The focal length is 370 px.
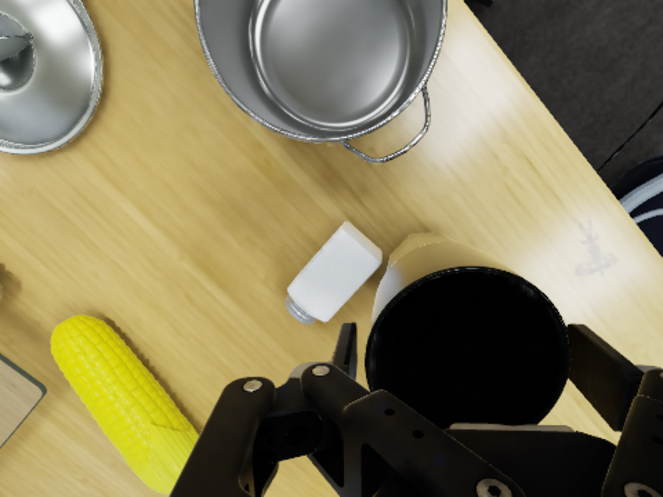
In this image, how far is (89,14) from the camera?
243 mm

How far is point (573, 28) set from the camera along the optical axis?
89.9 centimetres

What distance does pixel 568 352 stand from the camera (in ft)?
0.411

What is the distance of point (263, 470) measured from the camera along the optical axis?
10.5cm

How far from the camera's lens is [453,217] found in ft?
0.807

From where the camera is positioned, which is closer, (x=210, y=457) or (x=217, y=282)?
(x=210, y=457)

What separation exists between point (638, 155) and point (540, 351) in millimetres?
1148

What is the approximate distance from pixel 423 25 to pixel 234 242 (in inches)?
7.29

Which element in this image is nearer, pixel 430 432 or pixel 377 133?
pixel 430 432

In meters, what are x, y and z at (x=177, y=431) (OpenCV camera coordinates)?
(-0.108, 0.131, 0.281)

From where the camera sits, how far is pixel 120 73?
255 millimetres

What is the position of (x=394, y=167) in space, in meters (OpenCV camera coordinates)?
(0.043, -0.054, 0.244)

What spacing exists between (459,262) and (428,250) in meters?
0.032

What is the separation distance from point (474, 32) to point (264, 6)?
12.9 cm

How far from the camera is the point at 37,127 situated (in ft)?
0.872

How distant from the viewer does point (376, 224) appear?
25.4 centimetres
